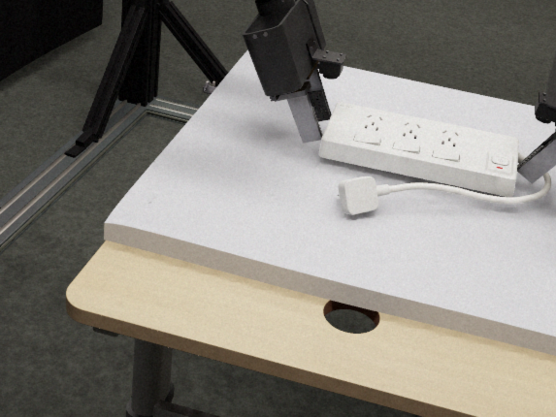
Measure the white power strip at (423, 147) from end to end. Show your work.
Physical size ≈ 21.5 cm
Endpoints: (326, 127), (517, 168)
Size in the image = √((517 − 326)² + (168 − 127)²) = 195 px
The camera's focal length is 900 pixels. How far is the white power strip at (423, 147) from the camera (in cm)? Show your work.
Distance = focal length × physical size ÷ size in the image = 900 × 21.5 ÷ 195 = 99.2 cm
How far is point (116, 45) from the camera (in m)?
2.265
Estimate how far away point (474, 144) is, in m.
1.014
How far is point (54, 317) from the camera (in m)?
1.668
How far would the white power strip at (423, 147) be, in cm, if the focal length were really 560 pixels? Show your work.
Distance = focal length × physical size ÷ size in the image = 560 × 21.5 ÷ 195 = 61.7 cm
